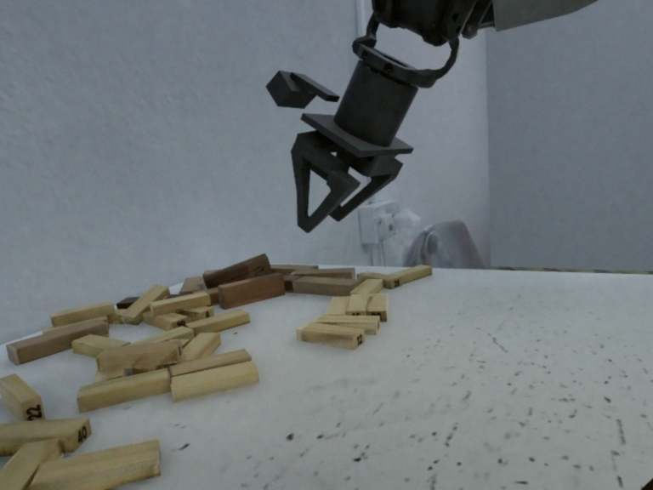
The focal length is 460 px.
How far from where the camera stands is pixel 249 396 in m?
0.27

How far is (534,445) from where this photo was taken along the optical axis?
0.20 metres

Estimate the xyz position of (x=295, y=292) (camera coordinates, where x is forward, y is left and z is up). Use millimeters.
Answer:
(484, 32, -49)

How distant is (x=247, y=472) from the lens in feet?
0.67

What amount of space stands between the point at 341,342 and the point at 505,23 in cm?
28.1

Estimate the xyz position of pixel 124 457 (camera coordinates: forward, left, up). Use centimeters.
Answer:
(20.4, 8.9, -9.3)

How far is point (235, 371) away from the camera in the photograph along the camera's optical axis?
0.932 feet

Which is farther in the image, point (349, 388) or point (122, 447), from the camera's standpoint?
point (349, 388)

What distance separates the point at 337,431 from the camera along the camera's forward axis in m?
0.23

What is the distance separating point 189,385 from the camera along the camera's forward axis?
0.889 feet

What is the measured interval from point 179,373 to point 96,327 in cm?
14.2

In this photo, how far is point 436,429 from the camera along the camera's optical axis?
22.3 cm

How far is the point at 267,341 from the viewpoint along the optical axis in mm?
354

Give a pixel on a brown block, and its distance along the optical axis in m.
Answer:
(298, 286), 0.480 m

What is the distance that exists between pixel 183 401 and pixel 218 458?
66mm

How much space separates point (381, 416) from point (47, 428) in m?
0.17

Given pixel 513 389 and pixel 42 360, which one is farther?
pixel 42 360

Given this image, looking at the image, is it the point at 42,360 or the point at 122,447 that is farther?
the point at 42,360

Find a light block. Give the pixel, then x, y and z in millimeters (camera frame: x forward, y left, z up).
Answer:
(107, 472), at (198, 93, -97)
